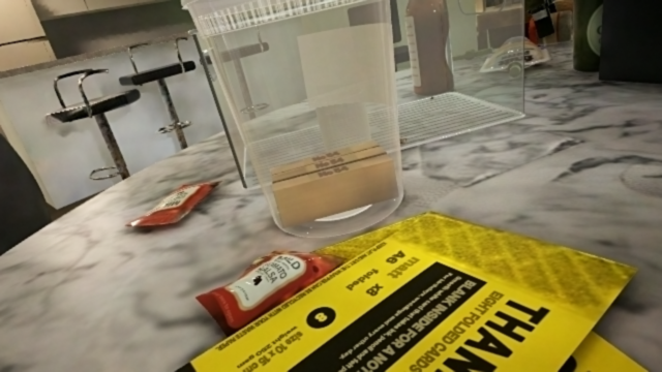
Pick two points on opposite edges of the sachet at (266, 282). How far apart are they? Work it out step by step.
Actual size ≈ 5.7 cm
Edge pixels: (212, 317), (313, 253)
Size in pixels = √((313 − 212)² + (317 − 253)²) = 120 px
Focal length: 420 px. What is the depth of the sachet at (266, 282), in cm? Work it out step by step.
Depth = focal length × actual size ÷ size in pixels = 420 × 5.7 ÷ 120 = 19.9 cm
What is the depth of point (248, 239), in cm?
26.2
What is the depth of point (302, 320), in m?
0.174
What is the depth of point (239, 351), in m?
0.164
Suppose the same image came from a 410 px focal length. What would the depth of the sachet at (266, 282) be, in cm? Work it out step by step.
Depth = focal length × actual size ÷ size in pixels = 410 × 5.7 ÷ 120 = 19.5 cm
